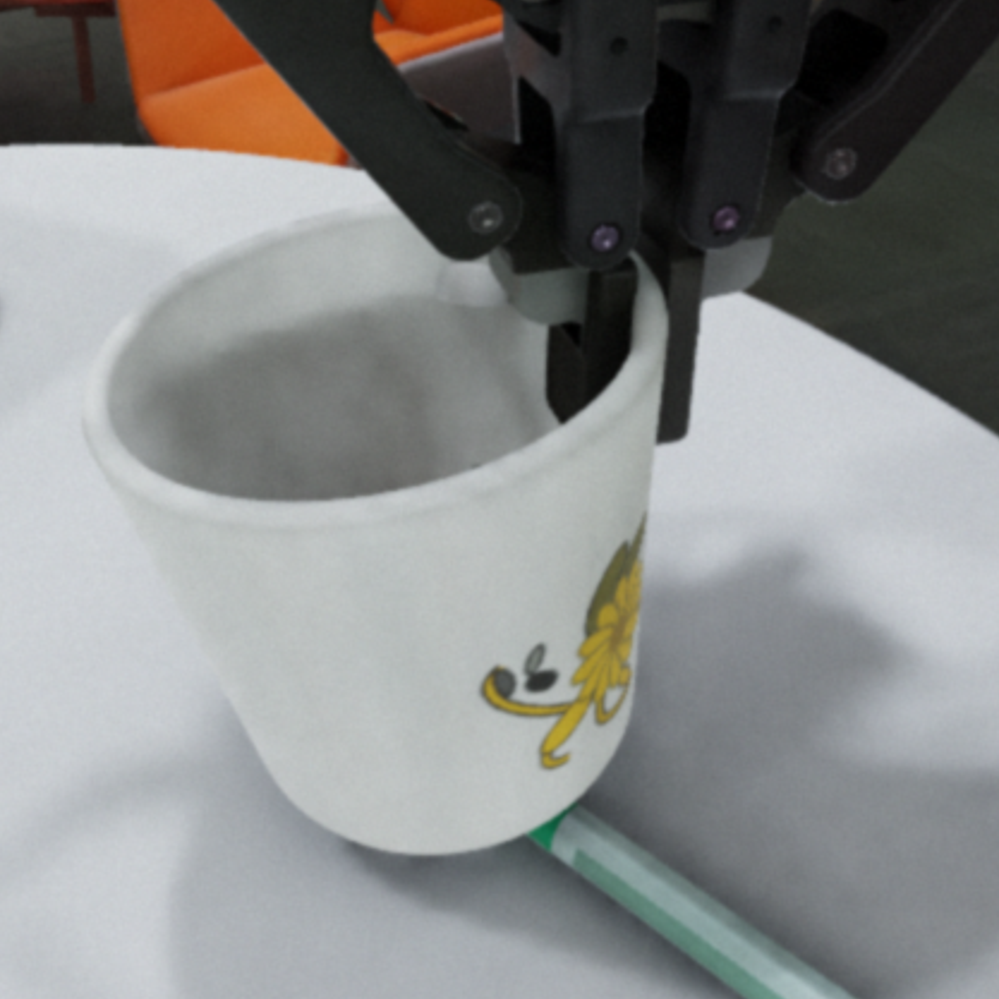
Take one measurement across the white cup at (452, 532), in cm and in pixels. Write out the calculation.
Actual size ≈ 8.0 cm
Edges: (120, 501), (643, 551)
Apparent size = sqrt((643 - 120)^2 + (551 - 501)^2) = 525 px
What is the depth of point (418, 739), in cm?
17.5
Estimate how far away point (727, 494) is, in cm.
29.5
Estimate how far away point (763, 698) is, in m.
0.240
